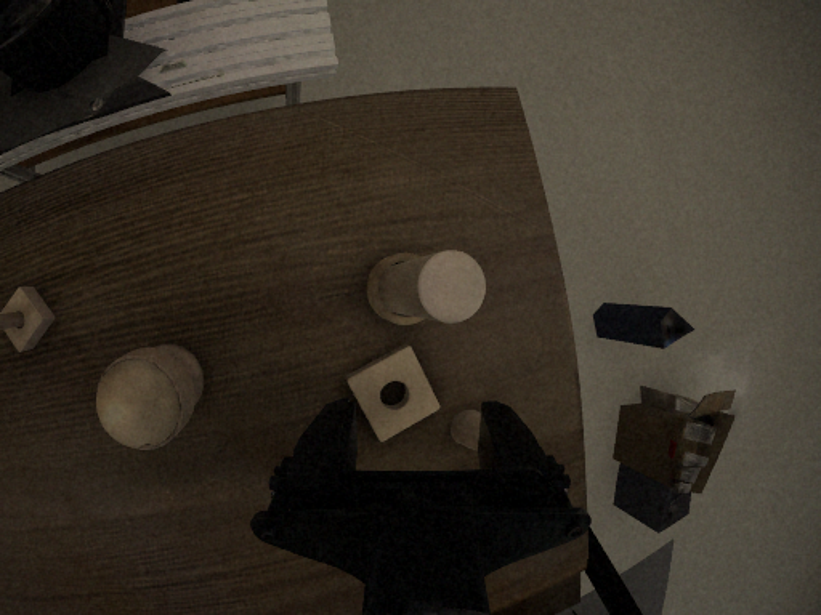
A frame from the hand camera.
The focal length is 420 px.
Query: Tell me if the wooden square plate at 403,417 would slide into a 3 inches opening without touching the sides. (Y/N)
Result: Y
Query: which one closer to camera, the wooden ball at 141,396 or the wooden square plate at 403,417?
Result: wooden ball
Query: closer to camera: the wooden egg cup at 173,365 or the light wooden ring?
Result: wooden egg cup
